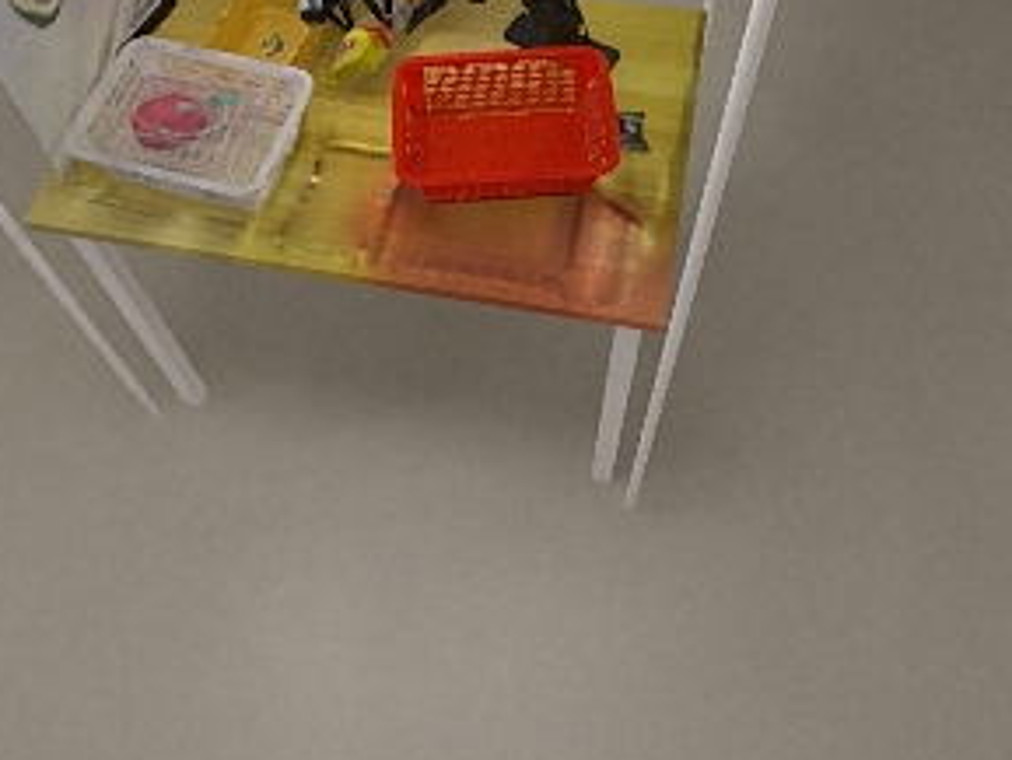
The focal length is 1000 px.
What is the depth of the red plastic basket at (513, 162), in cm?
150.2
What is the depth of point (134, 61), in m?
1.617
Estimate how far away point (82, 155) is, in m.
1.500
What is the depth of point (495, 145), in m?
1.599
